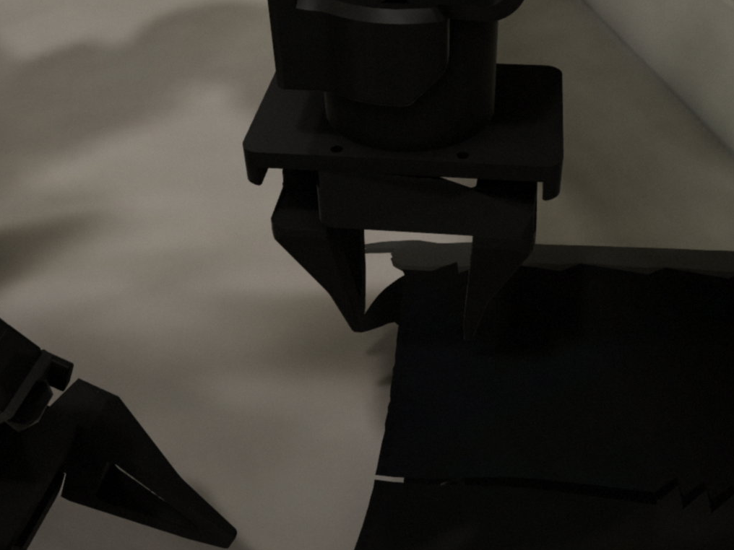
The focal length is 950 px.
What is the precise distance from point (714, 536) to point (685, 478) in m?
0.02

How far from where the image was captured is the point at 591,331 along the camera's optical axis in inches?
15.43

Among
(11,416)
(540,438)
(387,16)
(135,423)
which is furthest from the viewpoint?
(135,423)

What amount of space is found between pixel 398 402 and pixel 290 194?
0.316ft

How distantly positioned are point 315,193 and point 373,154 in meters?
0.04

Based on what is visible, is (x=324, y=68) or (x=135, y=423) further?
(x=135, y=423)

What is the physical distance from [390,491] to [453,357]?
69mm

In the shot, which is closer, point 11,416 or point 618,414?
point 11,416

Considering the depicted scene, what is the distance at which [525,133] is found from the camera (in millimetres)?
303

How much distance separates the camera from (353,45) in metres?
0.27

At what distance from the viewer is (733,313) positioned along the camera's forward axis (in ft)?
1.30

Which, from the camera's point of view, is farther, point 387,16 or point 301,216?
point 301,216

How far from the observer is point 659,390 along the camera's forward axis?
365mm

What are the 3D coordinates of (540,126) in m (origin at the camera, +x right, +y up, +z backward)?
(0.056, 0.048, -0.305)

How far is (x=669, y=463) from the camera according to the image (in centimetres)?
33.8

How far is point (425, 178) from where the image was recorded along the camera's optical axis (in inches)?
11.64

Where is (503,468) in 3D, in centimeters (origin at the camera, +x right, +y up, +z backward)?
(4.9, -6.9, -34.1)

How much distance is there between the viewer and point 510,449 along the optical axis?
34.7 cm

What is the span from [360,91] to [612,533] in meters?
0.17

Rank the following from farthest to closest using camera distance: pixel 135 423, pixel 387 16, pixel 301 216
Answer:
pixel 135 423 > pixel 301 216 > pixel 387 16

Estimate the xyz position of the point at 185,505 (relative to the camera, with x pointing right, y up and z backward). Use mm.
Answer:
(-72, -91, -380)

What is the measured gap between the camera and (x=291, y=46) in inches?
10.98

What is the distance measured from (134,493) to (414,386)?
0.13 meters
